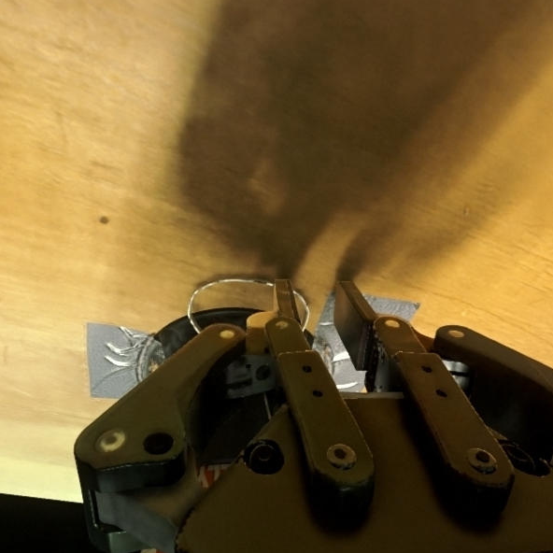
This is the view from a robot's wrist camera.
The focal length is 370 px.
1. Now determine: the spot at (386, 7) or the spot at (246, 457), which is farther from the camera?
the spot at (386, 7)
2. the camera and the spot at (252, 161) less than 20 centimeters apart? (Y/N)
Y
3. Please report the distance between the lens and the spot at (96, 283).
16.9 centimeters
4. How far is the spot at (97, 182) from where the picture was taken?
13.6 centimeters
